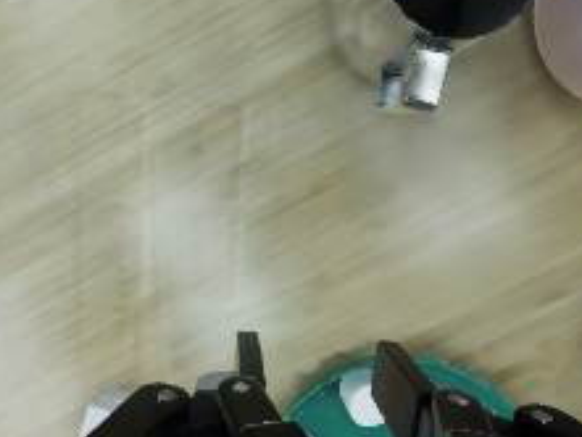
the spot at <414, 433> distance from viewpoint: 131 mm
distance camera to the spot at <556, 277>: 332 mm
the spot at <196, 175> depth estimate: 291 mm
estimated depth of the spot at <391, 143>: 304 mm
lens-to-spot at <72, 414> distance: 301 mm
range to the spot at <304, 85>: 292 mm
